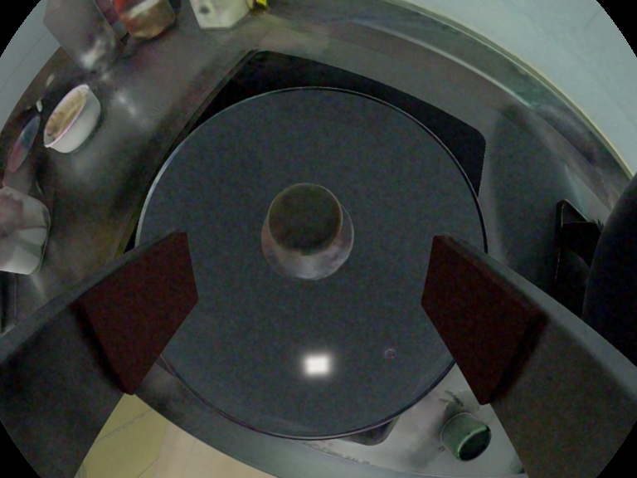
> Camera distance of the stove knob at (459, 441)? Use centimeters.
Around 14.5 centimeters.
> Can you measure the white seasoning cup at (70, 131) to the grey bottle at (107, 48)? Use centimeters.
Roughly 22.8 centimeters.
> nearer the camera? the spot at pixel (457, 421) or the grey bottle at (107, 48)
The spot at pixel (457, 421), it seems.
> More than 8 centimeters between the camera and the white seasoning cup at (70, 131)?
yes
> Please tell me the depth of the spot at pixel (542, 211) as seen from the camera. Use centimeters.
Roughly 22.3 centimeters.
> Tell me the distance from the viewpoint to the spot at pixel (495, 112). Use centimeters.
Close to 25.1 centimeters.
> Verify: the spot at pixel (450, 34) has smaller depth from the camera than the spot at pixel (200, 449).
yes
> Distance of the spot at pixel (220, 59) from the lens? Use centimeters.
That's 27.4 centimeters.
